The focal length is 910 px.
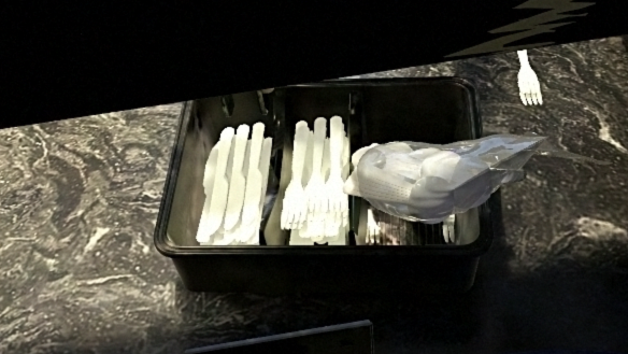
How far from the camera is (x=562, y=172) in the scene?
97.1 cm

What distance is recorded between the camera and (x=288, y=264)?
0.85m

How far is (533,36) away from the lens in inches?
15.91

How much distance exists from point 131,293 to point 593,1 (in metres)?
0.62

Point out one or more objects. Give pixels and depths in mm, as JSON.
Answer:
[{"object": "disposable fork", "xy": [300, 201], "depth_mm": 898}]

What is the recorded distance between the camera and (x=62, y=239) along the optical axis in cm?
95.7

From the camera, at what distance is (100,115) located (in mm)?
1085

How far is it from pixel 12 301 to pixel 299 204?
0.30 meters

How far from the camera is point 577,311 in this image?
0.85 metres

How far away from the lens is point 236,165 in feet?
3.12

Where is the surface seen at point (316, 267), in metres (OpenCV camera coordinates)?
(0.002, 0.084, 0.849)

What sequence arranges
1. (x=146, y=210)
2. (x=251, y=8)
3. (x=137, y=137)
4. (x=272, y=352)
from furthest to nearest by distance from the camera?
(x=137, y=137)
(x=146, y=210)
(x=272, y=352)
(x=251, y=8)

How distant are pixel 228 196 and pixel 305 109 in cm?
13.6

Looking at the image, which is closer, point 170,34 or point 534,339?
point 170,34

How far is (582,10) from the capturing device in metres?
0.40

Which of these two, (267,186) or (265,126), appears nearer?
(267,186)

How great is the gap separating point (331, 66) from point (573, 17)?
0.11 metres

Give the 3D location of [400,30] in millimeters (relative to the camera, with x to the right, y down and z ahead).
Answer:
(37, -62, 390)
